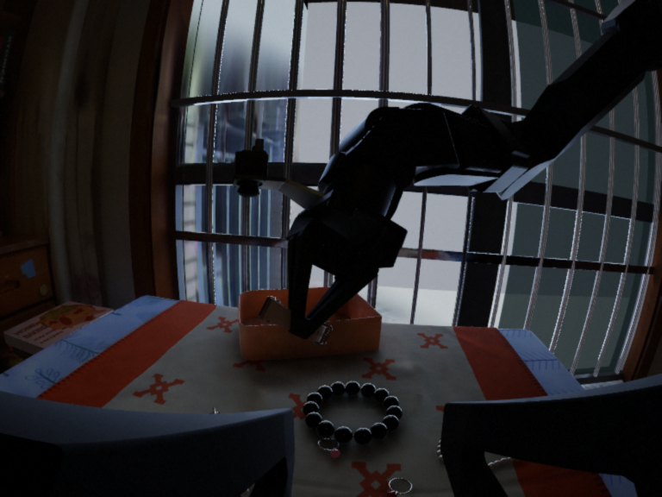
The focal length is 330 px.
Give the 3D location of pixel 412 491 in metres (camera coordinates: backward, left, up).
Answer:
(-0.195, -0.061, -0.181)

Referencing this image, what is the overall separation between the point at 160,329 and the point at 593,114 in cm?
70.9

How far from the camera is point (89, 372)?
0.967 feet

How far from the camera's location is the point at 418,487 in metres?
0.198

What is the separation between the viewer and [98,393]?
26.5 cm

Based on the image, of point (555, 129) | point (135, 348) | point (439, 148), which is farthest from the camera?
point (555, 129)

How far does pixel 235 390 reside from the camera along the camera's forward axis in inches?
12.41

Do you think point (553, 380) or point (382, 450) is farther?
point (553, 380)

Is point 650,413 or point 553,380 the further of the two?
point 553,380

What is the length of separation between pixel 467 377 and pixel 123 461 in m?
0.406

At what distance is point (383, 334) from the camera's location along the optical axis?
0.470m

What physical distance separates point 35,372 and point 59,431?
44.5cm

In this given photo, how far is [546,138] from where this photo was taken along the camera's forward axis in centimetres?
43.6

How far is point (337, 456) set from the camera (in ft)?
0.755

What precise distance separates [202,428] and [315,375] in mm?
354

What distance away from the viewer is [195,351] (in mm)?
384

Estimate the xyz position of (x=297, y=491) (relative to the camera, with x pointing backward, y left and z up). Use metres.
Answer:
(-0.195, 0.024, -0.176)
